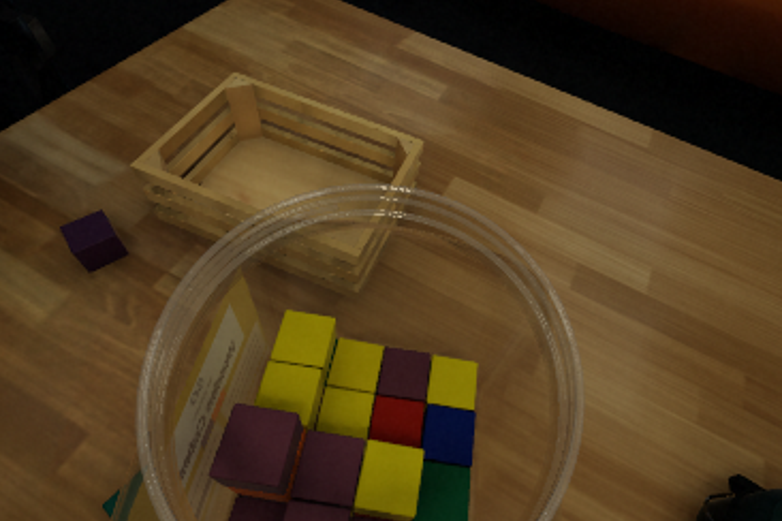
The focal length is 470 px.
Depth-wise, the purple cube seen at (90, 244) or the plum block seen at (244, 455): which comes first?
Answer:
the plum block
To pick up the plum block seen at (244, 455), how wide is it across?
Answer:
2.9 centimeters
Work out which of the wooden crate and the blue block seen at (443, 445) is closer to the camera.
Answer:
the blue block
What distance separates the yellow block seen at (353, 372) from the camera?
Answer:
24.4 centimeters
